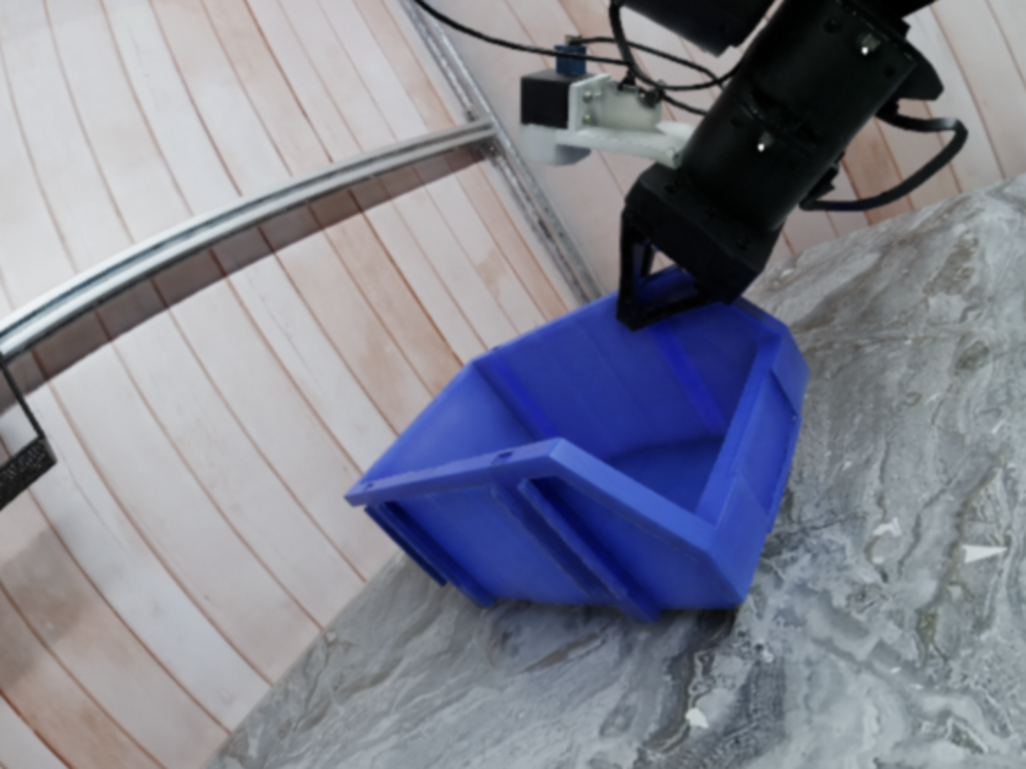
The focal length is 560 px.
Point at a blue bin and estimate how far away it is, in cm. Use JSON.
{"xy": [528, 477], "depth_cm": 20.8}
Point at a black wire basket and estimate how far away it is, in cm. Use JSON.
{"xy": [32, 454], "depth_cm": 22.4}
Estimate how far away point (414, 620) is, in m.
0.37
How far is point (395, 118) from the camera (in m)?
0.71
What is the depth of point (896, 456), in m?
0.26
